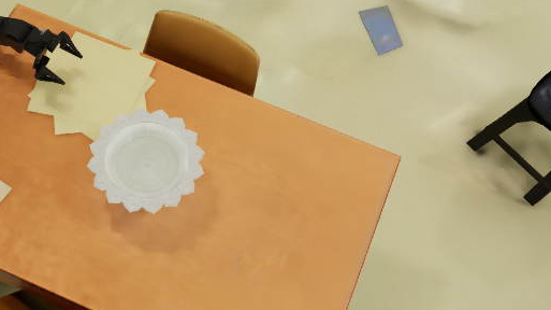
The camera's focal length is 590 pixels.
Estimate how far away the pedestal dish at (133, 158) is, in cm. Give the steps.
Actual size ≈ 28.8 cm
Edge pixels: (94, 156), (201, 166)
Apparent size = √((201 - 94)² + (166 - 156)²) = 107 px
Depth = focal length · actual size / apparent size = 590 · 28.8 / 107 = 158.8 cm
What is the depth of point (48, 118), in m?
1.790
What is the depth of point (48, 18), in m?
1.915
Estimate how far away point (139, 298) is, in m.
1.617
